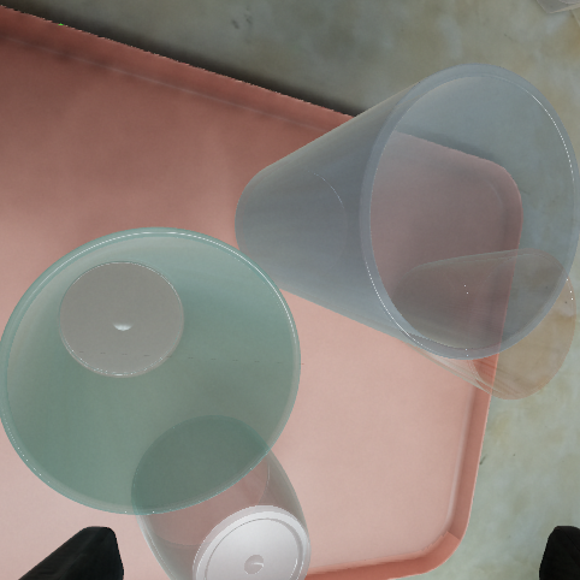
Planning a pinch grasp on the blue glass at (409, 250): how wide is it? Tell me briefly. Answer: Something like 100 millimetres.
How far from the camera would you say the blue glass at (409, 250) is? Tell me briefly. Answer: Approximately 237 millimetres.
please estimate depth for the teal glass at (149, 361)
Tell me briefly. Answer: Approximately 244 millimetres.
